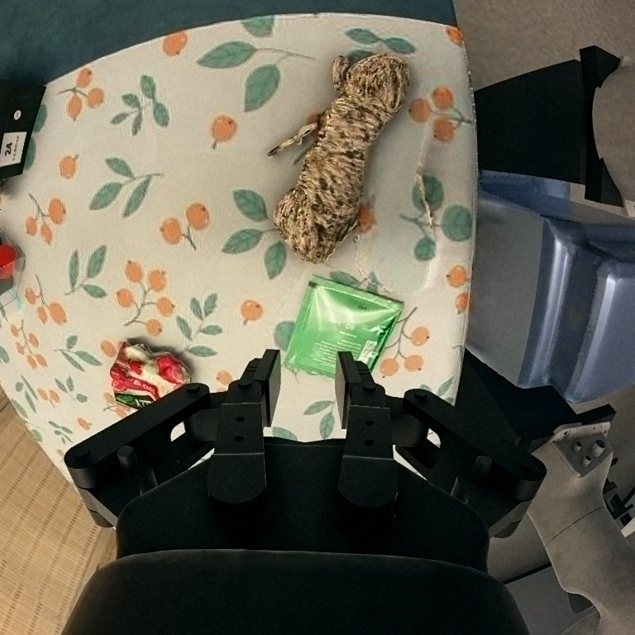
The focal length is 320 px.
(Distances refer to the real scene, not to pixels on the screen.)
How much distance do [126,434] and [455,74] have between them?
0.317 meters

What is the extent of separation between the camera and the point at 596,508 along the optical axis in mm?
259

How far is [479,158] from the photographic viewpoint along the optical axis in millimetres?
439

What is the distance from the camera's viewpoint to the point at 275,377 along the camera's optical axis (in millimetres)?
140

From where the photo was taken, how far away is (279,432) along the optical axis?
368 mm

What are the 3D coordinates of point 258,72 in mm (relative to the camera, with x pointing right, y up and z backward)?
(-47, 195, -200)

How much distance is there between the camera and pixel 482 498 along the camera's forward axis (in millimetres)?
67

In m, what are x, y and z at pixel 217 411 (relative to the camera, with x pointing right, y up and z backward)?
(-0.035, -0.033, -0.106)

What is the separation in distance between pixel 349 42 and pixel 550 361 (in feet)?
1.522

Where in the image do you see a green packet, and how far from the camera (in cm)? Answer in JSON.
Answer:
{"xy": [371, 323], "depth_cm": 29.2}

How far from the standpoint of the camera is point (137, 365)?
28.4 cm

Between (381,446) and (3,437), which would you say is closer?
(381,446)

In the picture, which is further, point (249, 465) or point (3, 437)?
point (3, 437)

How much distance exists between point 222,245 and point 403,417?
22.0cm

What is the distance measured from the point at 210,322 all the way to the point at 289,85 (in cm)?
22.6

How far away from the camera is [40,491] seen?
557 millimetres

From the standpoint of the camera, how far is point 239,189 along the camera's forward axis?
0.804 ft

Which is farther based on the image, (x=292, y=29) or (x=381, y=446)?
(x=292, y=29)
